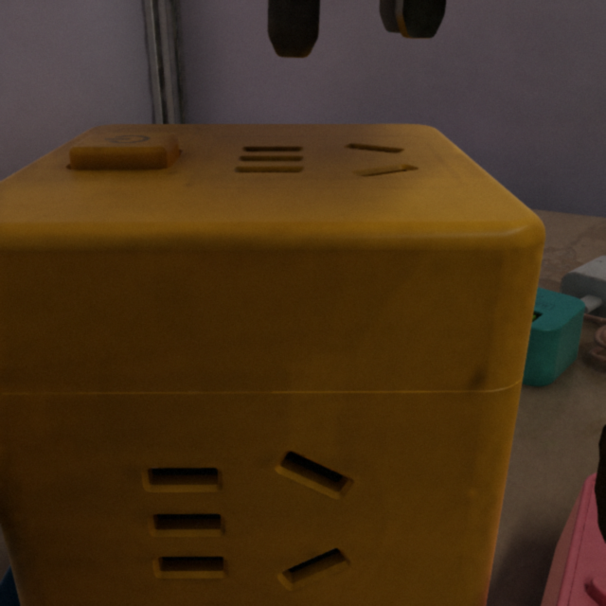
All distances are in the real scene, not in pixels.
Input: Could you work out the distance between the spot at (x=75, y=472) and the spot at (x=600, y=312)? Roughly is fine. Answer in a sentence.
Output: They're about 0.36 meters apart.
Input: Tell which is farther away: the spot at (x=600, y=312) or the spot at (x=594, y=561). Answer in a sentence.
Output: I'd go with the spot at (x=600, y=312).
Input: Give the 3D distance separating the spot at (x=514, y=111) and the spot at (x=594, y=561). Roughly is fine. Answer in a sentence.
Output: The distance is about 0.57 meters.
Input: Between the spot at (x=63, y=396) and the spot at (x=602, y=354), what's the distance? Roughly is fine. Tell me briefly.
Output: Somewhere around 0.33 meters.
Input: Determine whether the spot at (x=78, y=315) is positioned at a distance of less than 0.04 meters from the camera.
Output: no
